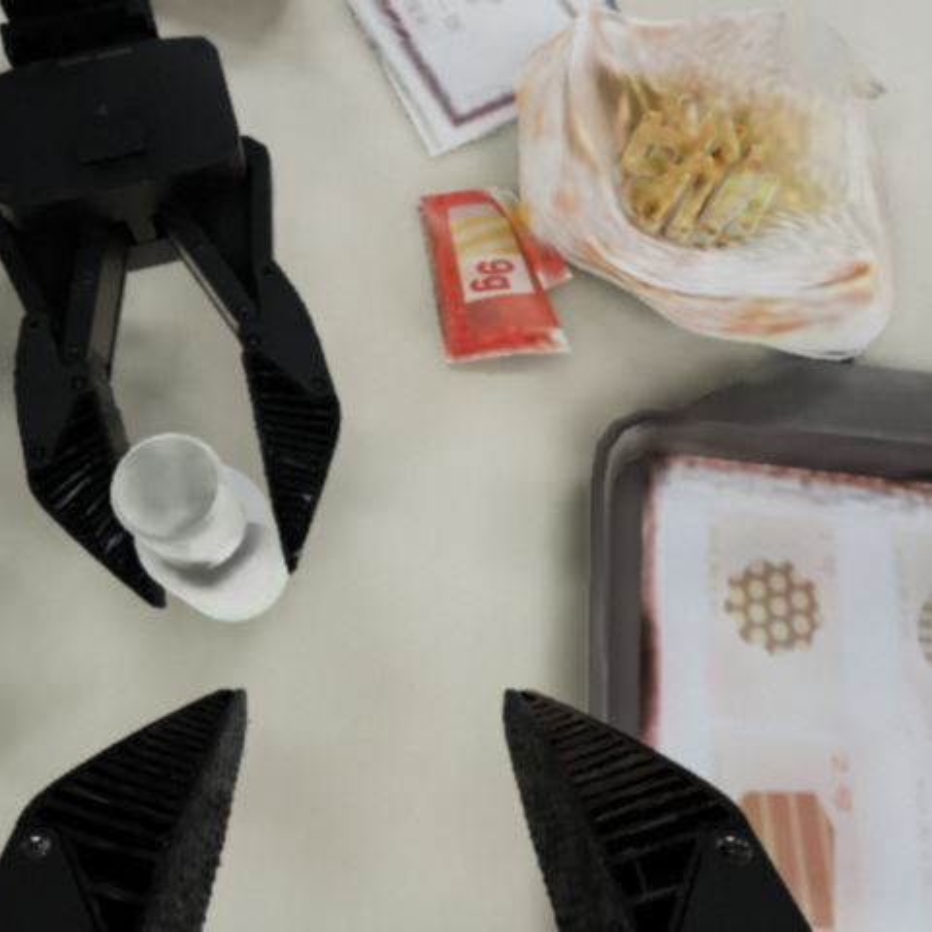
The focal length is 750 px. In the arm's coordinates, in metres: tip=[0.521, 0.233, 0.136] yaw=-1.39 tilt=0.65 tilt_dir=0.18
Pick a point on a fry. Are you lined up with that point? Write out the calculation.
Fry: pixel (725, 127)
Spot straight below the gripper: (367, 700)
Offset right in the picture ≈ 0.147 m
Offset up in the picture ≈ 0.223 m
Picture right, in the arm's axes = (cos(yaw), sin(yaw)) = (cos(-1.39), sin(-1.39)) = (0.180, -0.984)
Picture up, in the arm's axes = (-sin(yaw), cos(yaw)) = (0.984, 0.180)
Move = offset right · picture right + offset up · picture up = 0.147 · (0.180, -0.984) + 0.223 · (0.984, 0.180) = (0.246, -0.105) m
Goal = tip + move = (0.521, 0.233) + (0.246, -0.105) = (0.767, 0.128) m
Length of the move = √(0.246² + (-0.105)²) = 0.267 m
Lined up (within 0.02 m)? 0.267 ≥ 0.02, so no
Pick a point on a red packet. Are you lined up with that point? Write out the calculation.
Red packet: pixel (470, 226)
Spot straight below the gripper: (367, 700)
Offset right in the picture ≈ 0.046 m
Offset up in the picture ≈ 0.200 m
Picture right, in the arm's axes = (cos(yaw), sin(yaw)) = (cos(-1.39), sin(-1.39)) = (0.180, -0.984)
Picture up, in the arm's axes = (-sin(yaw), cos(yaw)) = (0.984, 0.180)
Move = offset right · picture right + offset up · picture up = 0.046 · (0.180, -0.984) + 0.200 · (0.984, 0.180) = (0.205, -0.009) m
Goal = tip + move = (0.521, 0.233) + (0.205, -0.009) = (0.726, 0.224) m
Length of the move = √(0.205² + (-0.009)²) = 0.205 m
Lined up (within 0.02 m)? 0.205 ≥ 0.02, so no
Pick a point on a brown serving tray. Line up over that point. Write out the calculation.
Brown serving tray: pixel (839, 418)
Spot straight below the gripper: (367, 700)
Offset right in the picture ≈ 0.184 m
Offset up in the picture ≈ 0.104 m
Picture right, in the arm's axes = (cos(yaw), sin(yaw)) = (cos(-1.39), sin(-1.39)) = (0.180, -0.984)
Picture up, in the arm's axes = (-sin(yaw), cos(yaw)) = (0.984, 0.180)
Move = offset right · picture right + offset up · picture up = 0.184 · (0.180, -0.984) + 0.104 · (0.984, 0.180) = (0.135, -0.162) m
Goal = tip + move = (0.521, 0.233) + (0.135, -0.162) = (0.656, 0.071) m
Length of the move = √(0.135² + (-0.162)²) = 0.211 m
Already lined up (within 0.02 m)? 0.211 ≥ 0.02, so no
